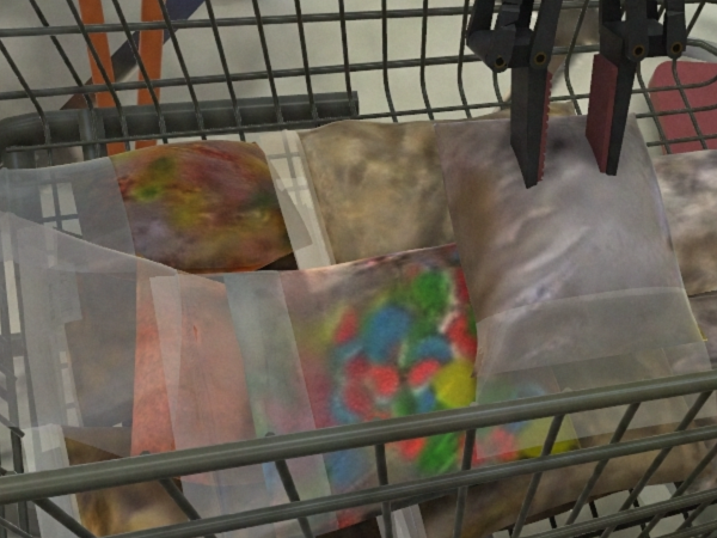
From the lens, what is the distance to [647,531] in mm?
630

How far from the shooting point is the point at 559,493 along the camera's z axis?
2.029 feet

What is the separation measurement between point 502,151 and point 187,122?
31.5cm

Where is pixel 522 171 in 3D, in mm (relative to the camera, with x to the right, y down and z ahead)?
(80, -47, 607)

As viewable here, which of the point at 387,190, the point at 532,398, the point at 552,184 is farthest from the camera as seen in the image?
the point at 387,190

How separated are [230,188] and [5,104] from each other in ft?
2.235

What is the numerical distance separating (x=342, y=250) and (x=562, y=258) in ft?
0.474

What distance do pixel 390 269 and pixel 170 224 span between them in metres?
0.140

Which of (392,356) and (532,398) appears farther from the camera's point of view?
(392,356)

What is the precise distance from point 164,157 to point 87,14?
368 mm

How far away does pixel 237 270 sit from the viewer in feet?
2.386

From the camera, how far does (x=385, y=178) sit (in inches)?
28.06

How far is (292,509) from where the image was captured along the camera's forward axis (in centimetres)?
39.9

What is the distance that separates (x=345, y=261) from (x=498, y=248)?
11.5 cm

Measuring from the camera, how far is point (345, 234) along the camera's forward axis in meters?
0.694

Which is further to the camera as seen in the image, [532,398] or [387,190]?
[387,190]

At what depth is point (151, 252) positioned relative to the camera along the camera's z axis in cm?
70.5

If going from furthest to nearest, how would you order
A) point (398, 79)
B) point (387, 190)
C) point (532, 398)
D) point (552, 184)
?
point (398, 79) → point (387, 190) → point (552, 184) → point (532, 398)

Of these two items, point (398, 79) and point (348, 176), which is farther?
point (398, 79)

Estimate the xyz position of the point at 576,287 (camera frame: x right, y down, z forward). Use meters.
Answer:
(0.104, 0.009, 0.593)

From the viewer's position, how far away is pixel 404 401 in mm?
621

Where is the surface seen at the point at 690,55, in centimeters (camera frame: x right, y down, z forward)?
(41.2, -26.5, 155.4)

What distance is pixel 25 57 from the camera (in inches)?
55.01
